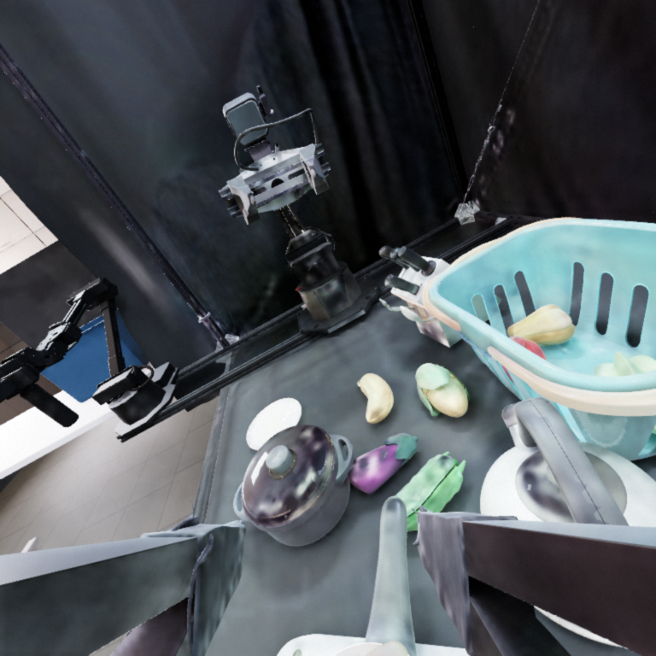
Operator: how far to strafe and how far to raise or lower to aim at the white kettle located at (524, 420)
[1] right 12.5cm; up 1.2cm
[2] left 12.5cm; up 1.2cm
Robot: 1
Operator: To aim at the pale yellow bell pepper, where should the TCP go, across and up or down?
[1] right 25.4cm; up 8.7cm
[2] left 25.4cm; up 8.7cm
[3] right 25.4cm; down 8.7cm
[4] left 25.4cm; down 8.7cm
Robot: 1
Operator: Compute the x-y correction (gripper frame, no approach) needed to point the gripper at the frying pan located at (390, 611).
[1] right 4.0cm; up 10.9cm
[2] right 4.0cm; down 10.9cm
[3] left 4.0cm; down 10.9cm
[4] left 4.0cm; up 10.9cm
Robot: 2
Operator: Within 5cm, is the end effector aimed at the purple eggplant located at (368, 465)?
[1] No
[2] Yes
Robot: 1
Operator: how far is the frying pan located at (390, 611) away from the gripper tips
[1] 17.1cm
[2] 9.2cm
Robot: 1
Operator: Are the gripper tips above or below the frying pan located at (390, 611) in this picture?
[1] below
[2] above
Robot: 2
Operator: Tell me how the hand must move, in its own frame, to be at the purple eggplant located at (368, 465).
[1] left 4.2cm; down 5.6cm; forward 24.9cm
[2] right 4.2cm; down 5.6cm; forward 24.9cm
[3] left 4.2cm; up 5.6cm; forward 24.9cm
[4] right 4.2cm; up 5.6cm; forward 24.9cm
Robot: 2
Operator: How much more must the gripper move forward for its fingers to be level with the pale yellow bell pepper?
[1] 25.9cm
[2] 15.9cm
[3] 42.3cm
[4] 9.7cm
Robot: 1
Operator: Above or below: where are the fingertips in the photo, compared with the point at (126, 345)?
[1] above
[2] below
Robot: 2
